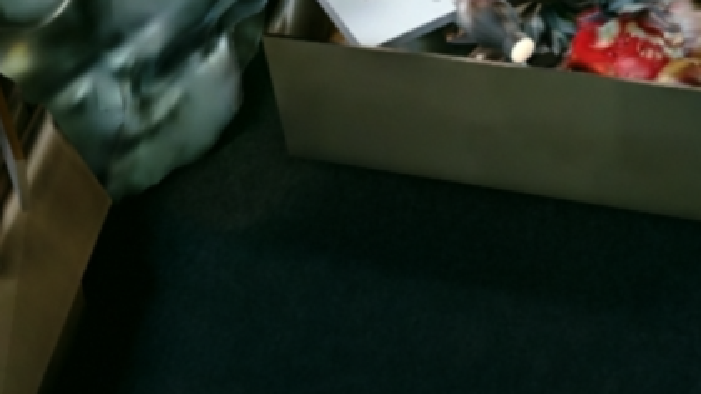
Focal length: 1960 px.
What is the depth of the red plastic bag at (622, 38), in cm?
203.2
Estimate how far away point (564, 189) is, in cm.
203.2
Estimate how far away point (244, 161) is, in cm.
209.4
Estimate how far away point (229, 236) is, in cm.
201.8
